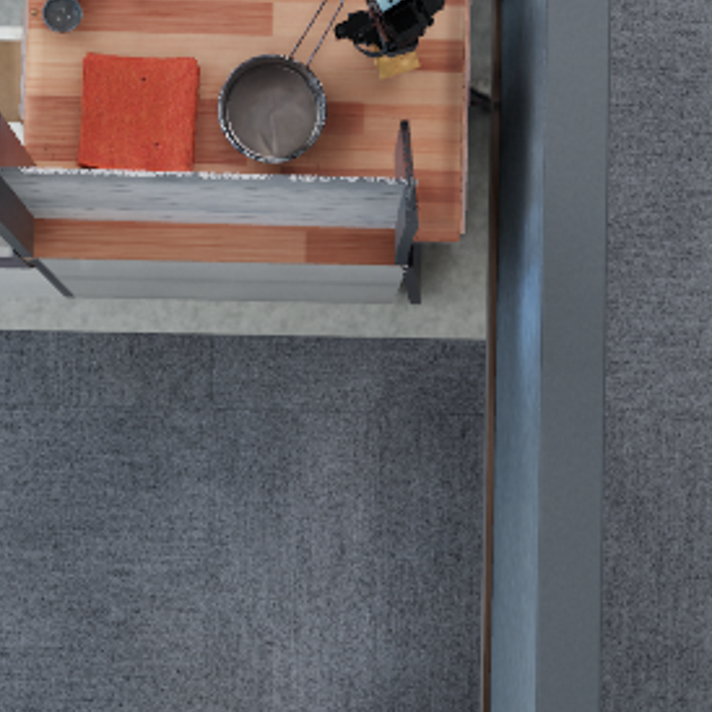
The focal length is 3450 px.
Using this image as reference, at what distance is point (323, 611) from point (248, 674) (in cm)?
10.4

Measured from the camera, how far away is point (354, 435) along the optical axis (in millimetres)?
3731

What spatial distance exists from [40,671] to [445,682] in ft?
1.42

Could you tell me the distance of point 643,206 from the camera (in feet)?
12.30

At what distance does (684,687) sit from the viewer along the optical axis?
3724mm

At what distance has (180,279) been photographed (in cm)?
341.7

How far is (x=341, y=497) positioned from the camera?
3727mm

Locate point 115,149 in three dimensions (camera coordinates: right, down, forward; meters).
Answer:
(-0.220, -0.189, 3.170)

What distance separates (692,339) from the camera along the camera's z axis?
374.2 centimetres

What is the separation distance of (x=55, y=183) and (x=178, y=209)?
22.5 cm

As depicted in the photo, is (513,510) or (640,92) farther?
(640,92)

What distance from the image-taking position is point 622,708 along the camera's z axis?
3.72m

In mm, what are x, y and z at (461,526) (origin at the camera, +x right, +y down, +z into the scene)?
(113, 183, 3728)

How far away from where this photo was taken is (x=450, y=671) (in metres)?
3.72

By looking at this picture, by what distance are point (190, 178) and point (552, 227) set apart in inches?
14.37

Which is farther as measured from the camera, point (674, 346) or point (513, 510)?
point (674, 346)
